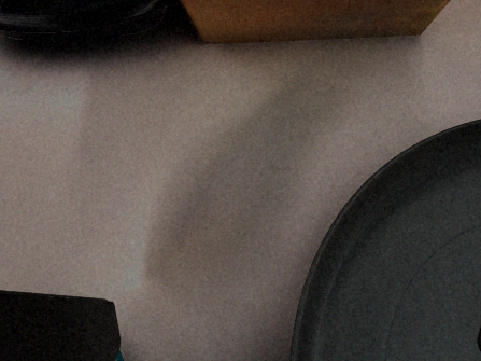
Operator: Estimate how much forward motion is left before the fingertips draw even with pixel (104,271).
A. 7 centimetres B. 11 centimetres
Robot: B
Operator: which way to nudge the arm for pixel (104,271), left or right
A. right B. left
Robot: B
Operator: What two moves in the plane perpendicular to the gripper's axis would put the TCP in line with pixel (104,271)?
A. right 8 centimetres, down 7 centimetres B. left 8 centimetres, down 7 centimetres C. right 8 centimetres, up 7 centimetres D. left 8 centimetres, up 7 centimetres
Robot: B
